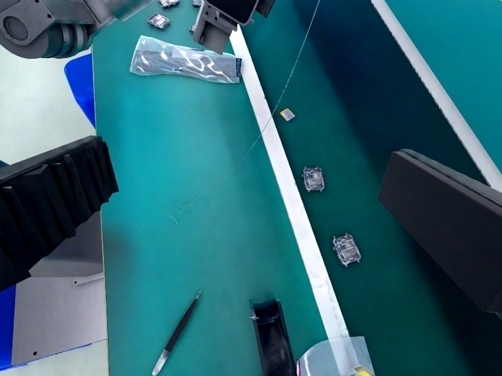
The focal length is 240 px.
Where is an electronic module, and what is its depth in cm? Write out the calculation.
Position in the image: (342, 247)
Opposite edges: (340, 237), (351, 262)
Size in the image = sqrt((351 - 340)**2 + (262 - 237)**2) = 27 px
Physical size ~ 4.8 cm
Distance from the camera = focal length * physical size / size in the image = 240 * 4.8 / 27 = 42.7 cm
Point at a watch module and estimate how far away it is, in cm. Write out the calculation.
Position in the image: (310, 175)
Opposite edges: (312, 167), (313, 190)
Size in the image = sqrt((313 - 312)**2 + (190 - 167)**2) = 23 px
Physical size ~ 5.0 cm
Distance from the camera = focal length * physical size / size in the image = 240 * 5.0 / 23 = 52.2 cm
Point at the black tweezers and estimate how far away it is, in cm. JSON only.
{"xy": [171, 343], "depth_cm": 38.7}
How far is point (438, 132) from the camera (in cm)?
55.3
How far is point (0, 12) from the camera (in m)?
0.33
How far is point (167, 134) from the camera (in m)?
0.53
